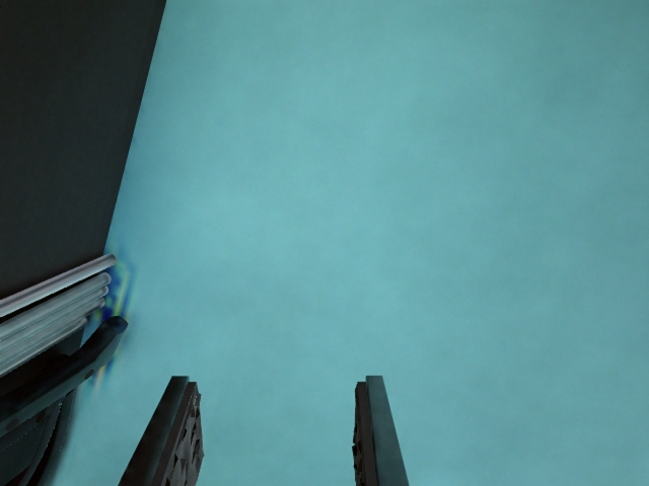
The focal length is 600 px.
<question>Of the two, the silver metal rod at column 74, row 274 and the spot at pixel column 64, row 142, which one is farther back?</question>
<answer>silver metal rod at column 74, row 274</answer>
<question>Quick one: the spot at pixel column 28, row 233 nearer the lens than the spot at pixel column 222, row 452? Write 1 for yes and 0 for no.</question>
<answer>1</answer>
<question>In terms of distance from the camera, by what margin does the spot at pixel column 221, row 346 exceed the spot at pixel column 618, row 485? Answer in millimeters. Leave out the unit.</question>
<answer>63</answer>
